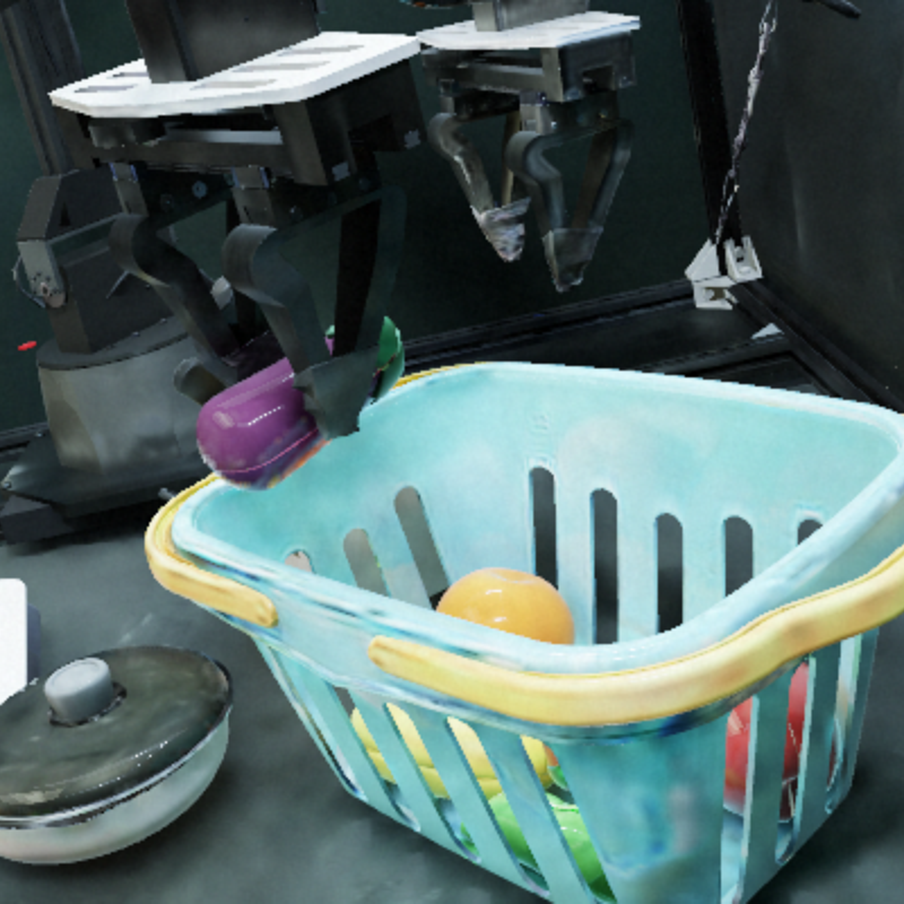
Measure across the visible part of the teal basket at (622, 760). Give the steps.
Real size ≈ 24.8 cm
Edges: (158, 582), (872, 671)
Apparent size = √((872 - 158)² + (671 - 582)²) = 720 px
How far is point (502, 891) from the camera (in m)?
0.457
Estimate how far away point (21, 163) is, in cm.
100.2
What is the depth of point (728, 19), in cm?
91.3
